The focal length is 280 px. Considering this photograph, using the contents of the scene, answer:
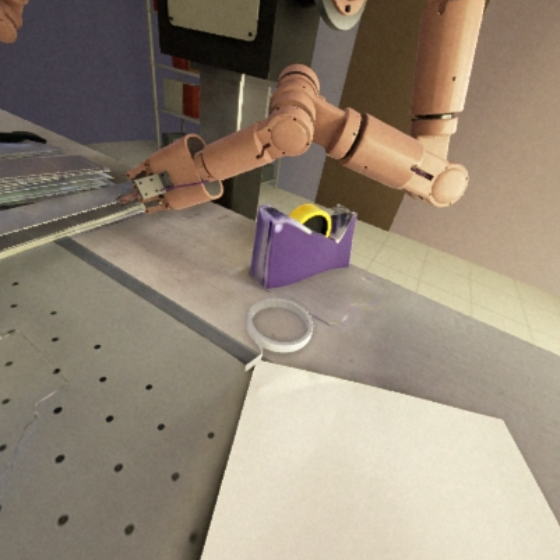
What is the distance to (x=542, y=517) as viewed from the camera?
0.24 meters

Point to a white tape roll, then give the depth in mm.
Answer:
(266, 344), 342 mm

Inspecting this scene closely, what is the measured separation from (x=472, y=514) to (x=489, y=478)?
0.153 feet

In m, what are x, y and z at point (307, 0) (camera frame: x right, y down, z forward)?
(0.054, -0.517, 0.502)

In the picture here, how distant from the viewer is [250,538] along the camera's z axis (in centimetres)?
19.8

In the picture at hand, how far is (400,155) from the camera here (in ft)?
1.15

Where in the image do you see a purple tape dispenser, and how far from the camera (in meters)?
[312,250], 0.453 meters

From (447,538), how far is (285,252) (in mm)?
345

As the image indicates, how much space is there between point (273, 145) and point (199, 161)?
10.8 centimetres

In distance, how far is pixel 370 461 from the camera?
0.25m

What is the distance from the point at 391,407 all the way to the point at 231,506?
0.18m

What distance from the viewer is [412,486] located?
0.24 metres

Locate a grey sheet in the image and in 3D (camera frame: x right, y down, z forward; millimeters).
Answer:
[16,217], at (-375, -92, 416)

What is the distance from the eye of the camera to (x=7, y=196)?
0.51 m

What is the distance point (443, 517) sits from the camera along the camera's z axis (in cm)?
22.4

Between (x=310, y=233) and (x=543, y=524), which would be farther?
(x=310, y=233)

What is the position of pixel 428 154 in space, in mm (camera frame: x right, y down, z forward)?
(209, -178, 376)

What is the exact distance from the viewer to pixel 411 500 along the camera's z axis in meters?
0.23

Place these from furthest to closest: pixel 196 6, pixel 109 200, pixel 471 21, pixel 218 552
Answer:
pixel 196 6, pixel 109 200, pixel 471 21, pixel 218 552

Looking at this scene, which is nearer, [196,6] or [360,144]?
[360,144]
